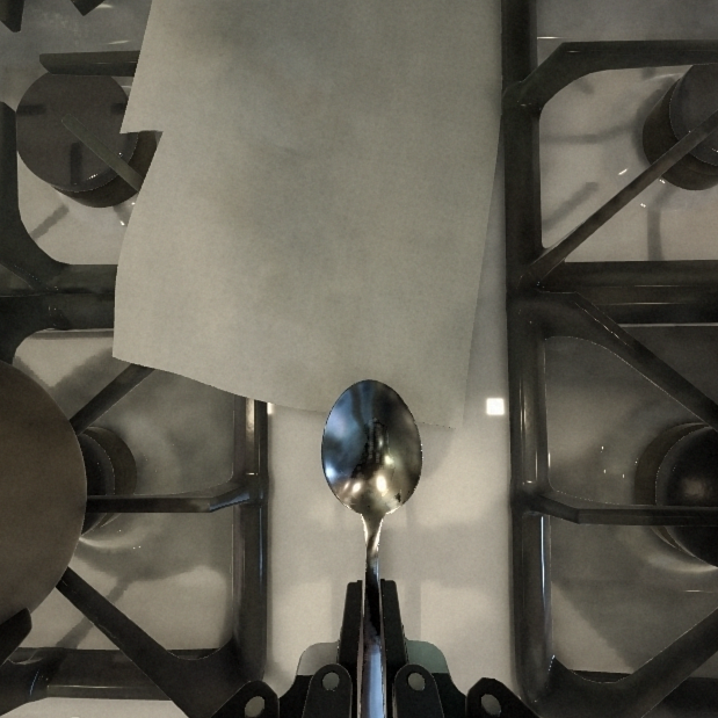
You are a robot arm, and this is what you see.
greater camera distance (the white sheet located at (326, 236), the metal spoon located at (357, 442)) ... The white sheet.
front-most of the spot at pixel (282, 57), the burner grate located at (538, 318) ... The burner grate located at (538, 318).
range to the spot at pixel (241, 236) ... 141 mm.
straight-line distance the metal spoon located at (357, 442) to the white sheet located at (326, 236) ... 117 mm.
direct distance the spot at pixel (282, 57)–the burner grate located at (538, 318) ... 201 mm.
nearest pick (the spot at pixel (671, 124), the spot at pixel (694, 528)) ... The spot at pixel (694, 528).
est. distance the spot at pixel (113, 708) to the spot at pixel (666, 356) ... 412 mm.
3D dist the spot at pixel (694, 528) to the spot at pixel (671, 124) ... 239 mm.
